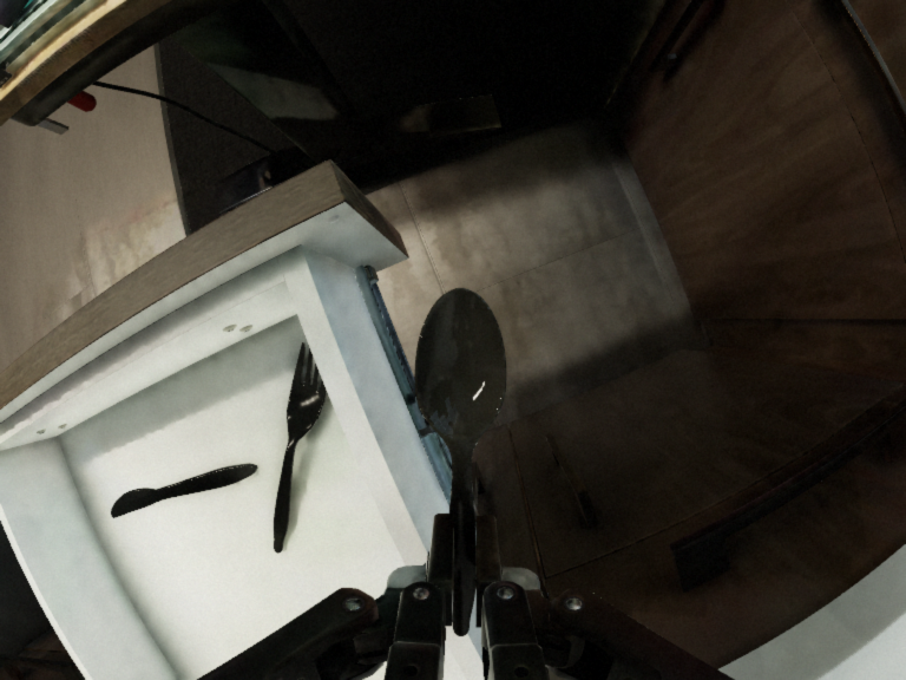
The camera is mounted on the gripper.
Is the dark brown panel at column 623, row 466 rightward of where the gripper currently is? Yes.
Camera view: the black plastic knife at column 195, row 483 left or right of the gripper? Left.
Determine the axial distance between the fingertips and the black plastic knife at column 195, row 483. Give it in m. 0.110 meters.
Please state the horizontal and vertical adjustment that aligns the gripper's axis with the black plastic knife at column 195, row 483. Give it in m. Left by 0.183 meters, down by 0.059 meters.
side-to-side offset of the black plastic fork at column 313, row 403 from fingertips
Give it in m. Left by 0.088 meters.
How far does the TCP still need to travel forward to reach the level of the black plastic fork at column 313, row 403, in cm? 11.8 centimeters.
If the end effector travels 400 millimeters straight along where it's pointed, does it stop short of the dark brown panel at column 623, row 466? No.
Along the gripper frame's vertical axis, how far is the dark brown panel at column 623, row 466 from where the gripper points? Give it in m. Down by 0.138 meters.
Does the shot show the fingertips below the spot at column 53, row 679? No.
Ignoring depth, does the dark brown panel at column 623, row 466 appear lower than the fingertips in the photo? No.
